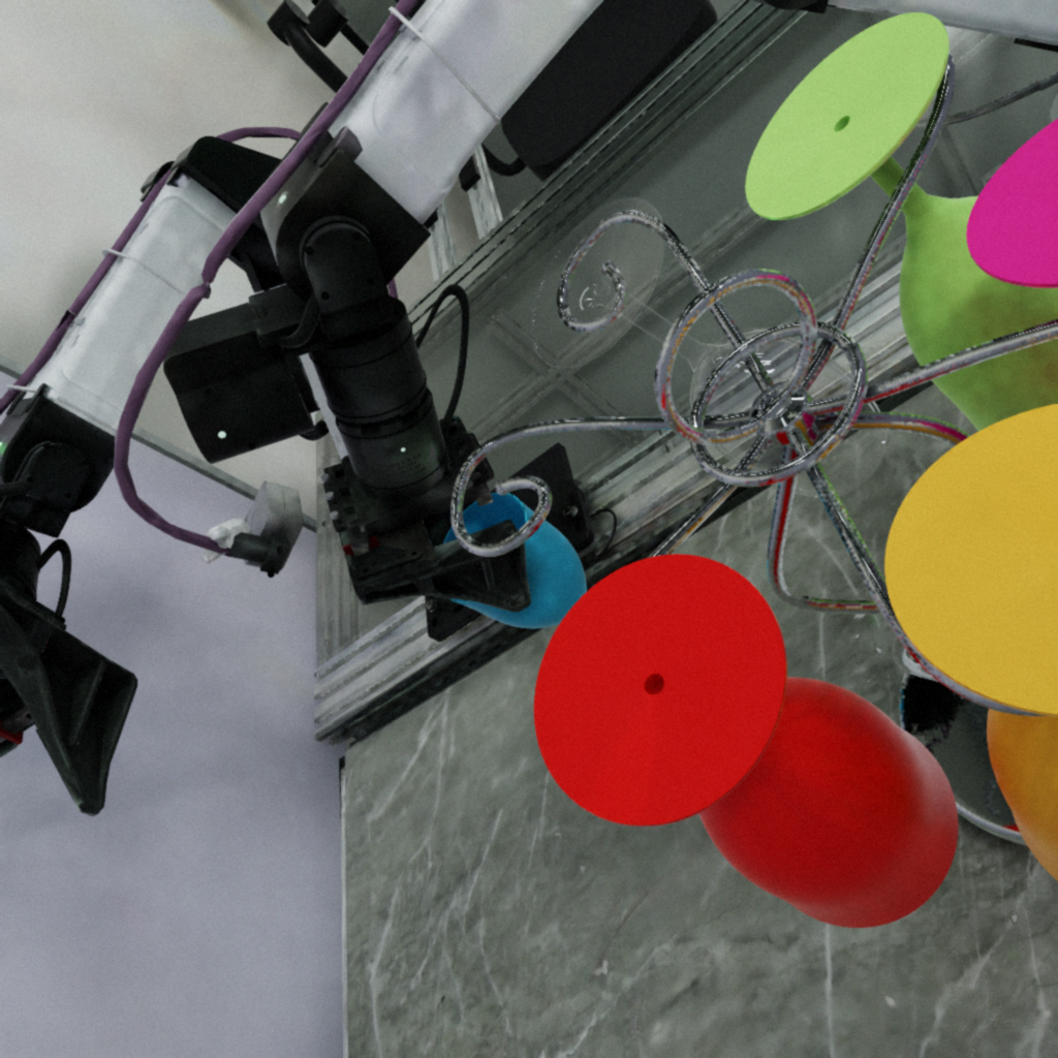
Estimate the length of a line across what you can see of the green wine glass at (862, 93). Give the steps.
Physical size ~ 7.6 cm
Opposite edges: (801, 216), (902, 14)
Size in the image = sqrt((902 - 801)**2 + (216 - 14)**2) = 226 px
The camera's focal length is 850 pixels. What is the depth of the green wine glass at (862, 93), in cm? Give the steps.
Depth = focal length * physical size / size in the image = 850 * 7.6 / 226 = 28.6 cm
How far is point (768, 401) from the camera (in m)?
0.27
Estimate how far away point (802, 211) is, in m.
0.28
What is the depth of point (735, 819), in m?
0.28
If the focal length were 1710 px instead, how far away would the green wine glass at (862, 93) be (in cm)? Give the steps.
Depth = focal length * physical size / size in the image = 1710 * 7.6 / 226 = 57.5 cm
